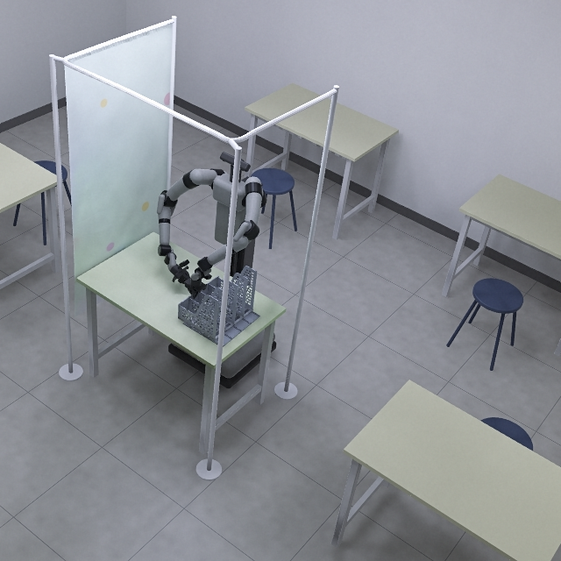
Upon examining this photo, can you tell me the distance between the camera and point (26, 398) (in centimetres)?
488.8

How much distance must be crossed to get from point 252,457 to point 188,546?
66.2 centimetres

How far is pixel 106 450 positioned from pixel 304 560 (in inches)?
48.52

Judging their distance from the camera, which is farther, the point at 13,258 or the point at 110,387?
the point at 13,258

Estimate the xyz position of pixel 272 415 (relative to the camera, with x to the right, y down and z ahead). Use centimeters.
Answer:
(-4.9, 78.9, 499.2)

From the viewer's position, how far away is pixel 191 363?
514.3 cm

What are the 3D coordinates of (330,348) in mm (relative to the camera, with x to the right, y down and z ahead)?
(317, 435, 5492)

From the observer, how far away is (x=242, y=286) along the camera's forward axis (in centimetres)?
439.0

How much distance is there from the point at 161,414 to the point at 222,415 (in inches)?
15.55

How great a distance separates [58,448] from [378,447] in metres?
1.804

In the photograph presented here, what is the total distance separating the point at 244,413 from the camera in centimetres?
498.4

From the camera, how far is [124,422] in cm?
482.9

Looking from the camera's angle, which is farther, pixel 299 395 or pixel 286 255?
pixel 286 255

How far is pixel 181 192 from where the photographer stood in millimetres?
4587

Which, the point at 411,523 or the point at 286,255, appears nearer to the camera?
the point at 411,523

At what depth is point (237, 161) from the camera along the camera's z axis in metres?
3.404

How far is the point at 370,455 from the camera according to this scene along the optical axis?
153.00 inches
